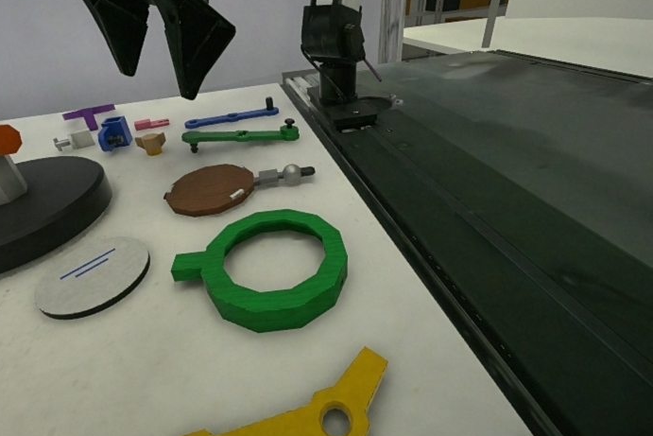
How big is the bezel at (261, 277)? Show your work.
Physical size: about 10.6 cm
Edges: (214, 305), (340, 233)
Size in pixels = sqrt((340 - 214)^2 + (305 - 233)^2) = 145 px
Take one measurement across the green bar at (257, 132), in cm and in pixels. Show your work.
Physical size: about 15.8 cm
Edges: (185, 142), (298, 128)
Size in pixels = sqrt((298 - 185)^2 + (142 - 128)^2) = 114 px
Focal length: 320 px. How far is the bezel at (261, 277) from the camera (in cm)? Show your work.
Depth = focal length * physical size / size in pixels = 320 * 10.6 / 145 = 23.4 cm
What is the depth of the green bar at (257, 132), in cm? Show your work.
Depth = focal length * physical size / size in pixels = 320 * 15.8 / 114 = 44.4 cm
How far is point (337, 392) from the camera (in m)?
0.163
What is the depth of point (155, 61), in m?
0.757
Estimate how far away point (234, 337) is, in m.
0.209
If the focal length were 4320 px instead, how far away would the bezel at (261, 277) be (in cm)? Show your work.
Depth = focal length * physical size / size in pixels = 4320 * 10.6 / 145 = 315.8 cm
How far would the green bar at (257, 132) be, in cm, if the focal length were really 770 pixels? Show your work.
Depth = focal length * physical size / size in pixels = 770 * 15.8 / 114 = 106.7 cm
